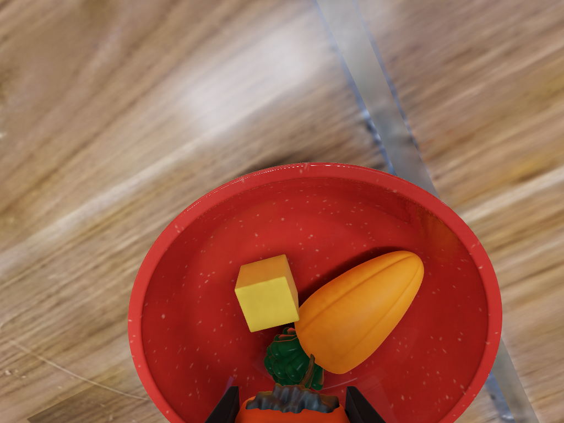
Does reaching the yellow block mean moving the hand left or right?
A. left
B. right
A
Gripper aimed at the orange toy vegetable, within 4 cm?
A. Yes
B. No
A
Tell me whether the jaws would still fall short of the orange toy vegetable once pushed 1.9 cm along their axis.
A. Yes
B. No
A
Report the yellow block's offset above or below the gripper's aim line in the end effector's frame.
up by 1.2 cm
